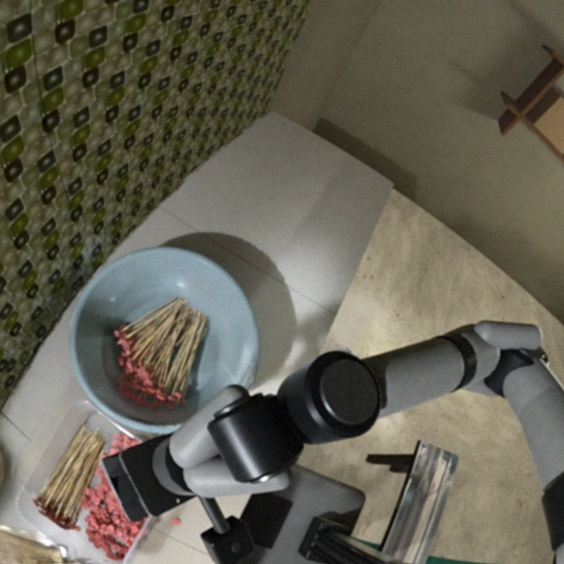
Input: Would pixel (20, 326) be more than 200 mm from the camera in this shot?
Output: yes
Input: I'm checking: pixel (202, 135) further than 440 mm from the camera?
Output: yes
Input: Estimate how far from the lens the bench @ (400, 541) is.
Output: around 789 mm
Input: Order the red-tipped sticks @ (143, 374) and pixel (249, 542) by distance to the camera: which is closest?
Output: pixel (249, 542)
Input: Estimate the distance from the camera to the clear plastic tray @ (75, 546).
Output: around 338 mm
